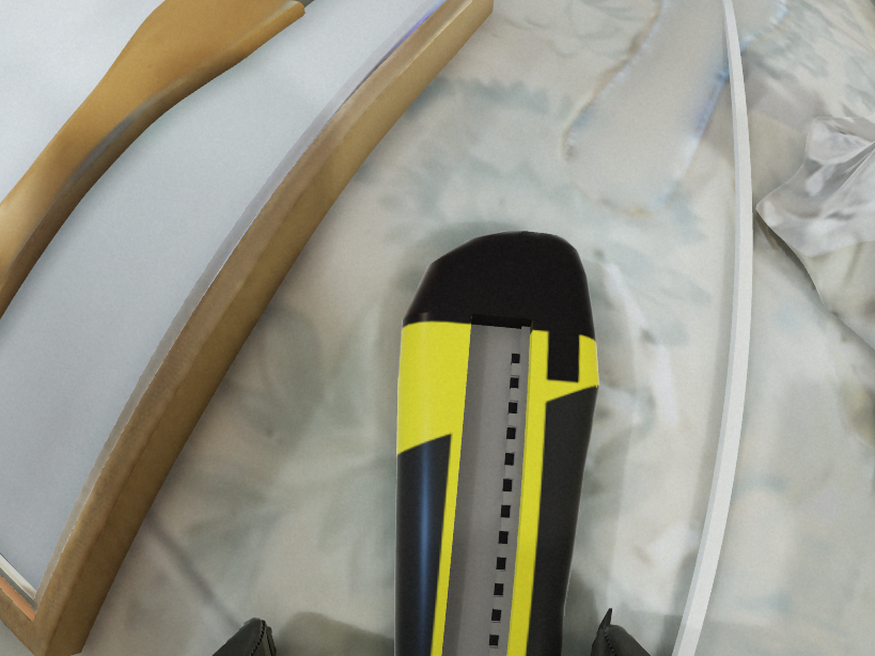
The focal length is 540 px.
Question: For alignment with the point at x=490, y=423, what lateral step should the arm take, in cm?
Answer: right 1 cm

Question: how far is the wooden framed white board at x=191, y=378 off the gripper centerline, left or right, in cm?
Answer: left 5 cm

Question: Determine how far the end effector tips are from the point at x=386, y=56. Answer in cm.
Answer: 14 cm

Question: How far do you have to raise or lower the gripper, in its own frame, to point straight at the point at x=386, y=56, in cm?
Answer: up 11 cm

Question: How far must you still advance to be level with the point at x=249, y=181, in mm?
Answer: 58 mm

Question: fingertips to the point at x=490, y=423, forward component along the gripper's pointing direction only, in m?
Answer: 0.02 m

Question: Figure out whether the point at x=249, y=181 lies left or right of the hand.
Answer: left

